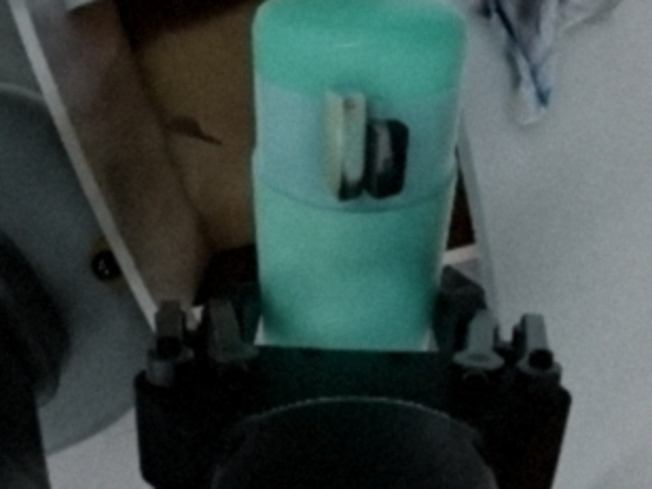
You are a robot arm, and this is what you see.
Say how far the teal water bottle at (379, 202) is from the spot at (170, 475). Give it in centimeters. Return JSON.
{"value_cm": 8.8}
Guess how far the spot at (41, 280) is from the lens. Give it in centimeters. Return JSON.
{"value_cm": 67.1}
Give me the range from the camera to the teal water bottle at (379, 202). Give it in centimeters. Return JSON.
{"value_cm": 15.5}
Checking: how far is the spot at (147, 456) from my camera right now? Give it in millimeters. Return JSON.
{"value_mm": 114}
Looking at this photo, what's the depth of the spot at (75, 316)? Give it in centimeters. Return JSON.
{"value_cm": 70.7}
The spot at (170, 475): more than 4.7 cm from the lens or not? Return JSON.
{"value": true}
